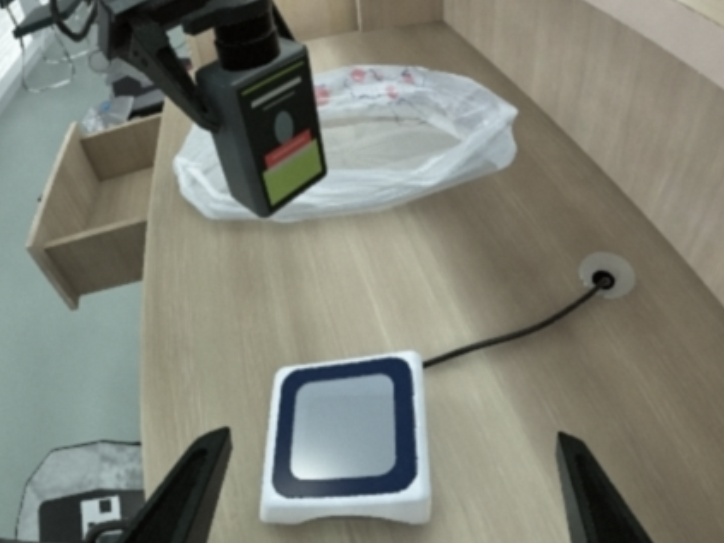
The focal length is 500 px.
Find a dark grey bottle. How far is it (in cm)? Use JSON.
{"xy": [274, 167], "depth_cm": 28.8}
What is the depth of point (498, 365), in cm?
35.3
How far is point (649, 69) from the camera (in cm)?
40.4
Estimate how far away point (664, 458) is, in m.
0.285
